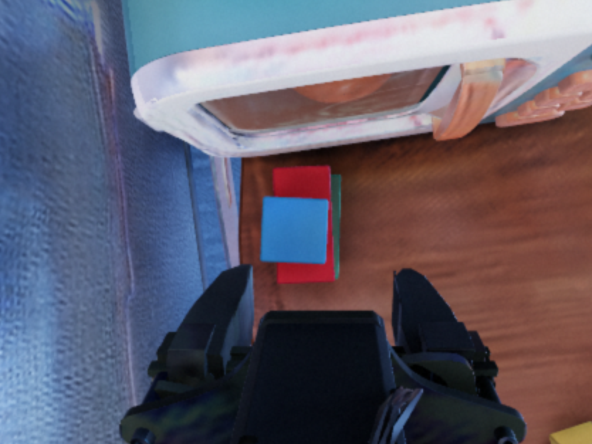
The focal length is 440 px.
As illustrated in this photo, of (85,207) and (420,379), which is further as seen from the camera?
(85,207)

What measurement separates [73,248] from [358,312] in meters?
0.316

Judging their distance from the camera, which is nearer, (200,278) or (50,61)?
(50,61)

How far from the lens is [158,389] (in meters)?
0.121

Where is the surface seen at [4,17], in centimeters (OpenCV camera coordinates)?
(-18.8, -13.3, 29.8)

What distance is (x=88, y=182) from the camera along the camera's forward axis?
0.370 metres

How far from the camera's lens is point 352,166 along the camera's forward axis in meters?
0.282

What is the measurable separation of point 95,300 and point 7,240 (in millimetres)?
89

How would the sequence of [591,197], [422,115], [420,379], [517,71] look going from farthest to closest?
1. [591,197]
2. [422,115]
3. [517,71]
4. [420,379]

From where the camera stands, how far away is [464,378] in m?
0.113

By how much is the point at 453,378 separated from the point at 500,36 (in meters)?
0.101

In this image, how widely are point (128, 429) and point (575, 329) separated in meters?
0.273

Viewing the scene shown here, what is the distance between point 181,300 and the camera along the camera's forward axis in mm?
498

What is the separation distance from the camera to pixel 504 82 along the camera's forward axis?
0.186m

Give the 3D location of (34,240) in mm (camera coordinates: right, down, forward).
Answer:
(-181, 12, 322)

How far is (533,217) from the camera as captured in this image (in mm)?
273

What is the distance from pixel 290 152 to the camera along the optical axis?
0.285 metres

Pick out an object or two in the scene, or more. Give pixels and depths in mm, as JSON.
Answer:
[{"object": "blue cube", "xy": [286, 223], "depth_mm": 196}]
